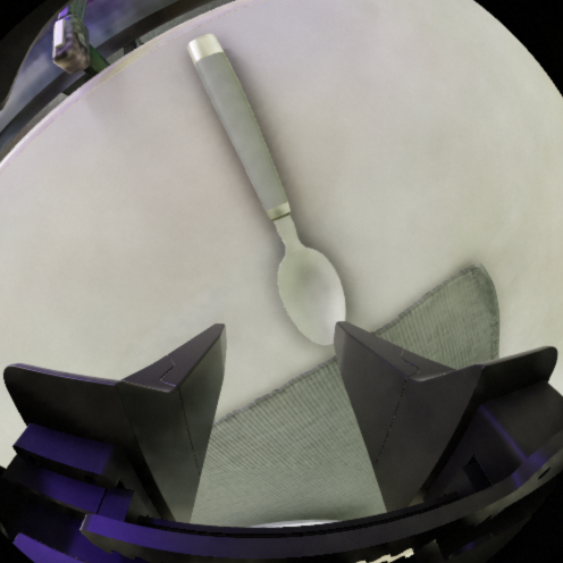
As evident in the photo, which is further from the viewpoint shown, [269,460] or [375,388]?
[269,460]

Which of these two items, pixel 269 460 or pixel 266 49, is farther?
pixel 269 460

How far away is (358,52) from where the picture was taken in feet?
0.38

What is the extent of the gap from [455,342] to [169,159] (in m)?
0.21

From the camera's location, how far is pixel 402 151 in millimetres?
134

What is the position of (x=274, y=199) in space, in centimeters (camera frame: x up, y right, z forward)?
(3.5, -0.3, 12.0)

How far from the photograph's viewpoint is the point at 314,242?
0.14m

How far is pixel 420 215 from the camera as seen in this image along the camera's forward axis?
0.15 meters

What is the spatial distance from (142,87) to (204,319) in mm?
121

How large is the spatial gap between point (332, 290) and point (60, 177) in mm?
150

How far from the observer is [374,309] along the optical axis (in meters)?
0.16

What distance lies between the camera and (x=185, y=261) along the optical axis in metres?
0.13

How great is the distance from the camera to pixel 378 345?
0.274 feet

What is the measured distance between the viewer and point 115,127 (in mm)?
108

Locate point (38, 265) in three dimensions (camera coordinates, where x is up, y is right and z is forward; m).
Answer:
(0.008, -0.132, 0.119)

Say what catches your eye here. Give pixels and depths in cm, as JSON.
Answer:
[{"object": "utensil", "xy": [321, 304], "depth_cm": 14.6}]

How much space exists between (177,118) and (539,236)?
269 mm

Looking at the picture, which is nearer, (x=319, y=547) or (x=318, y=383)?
(x=319, y=547)
